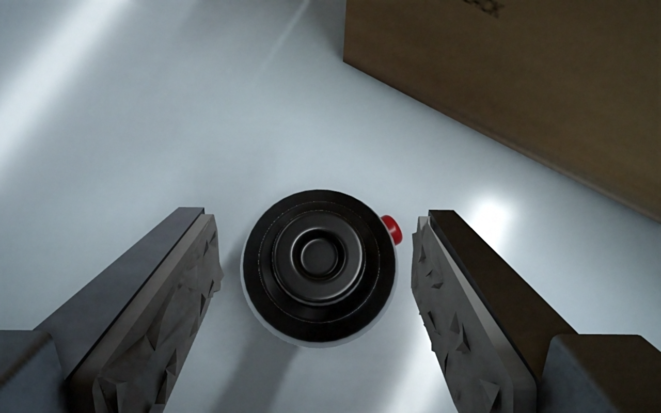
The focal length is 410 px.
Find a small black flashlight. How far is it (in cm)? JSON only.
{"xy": [330, 252], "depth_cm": 8.6}
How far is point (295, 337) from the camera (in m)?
0.091
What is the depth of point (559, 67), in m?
0.110
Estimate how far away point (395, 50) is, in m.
0.143
